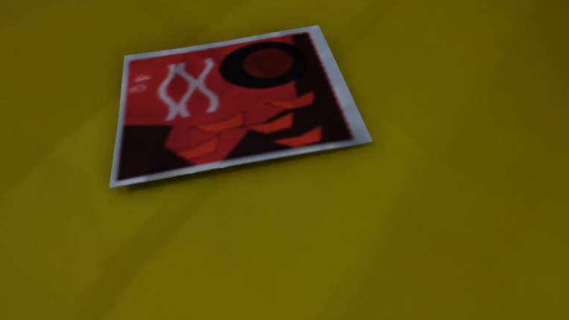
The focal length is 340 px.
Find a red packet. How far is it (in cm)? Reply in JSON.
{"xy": [296, 84], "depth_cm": 10.0}
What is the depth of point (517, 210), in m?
0.086
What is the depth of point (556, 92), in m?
0.105
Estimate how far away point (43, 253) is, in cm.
8.0
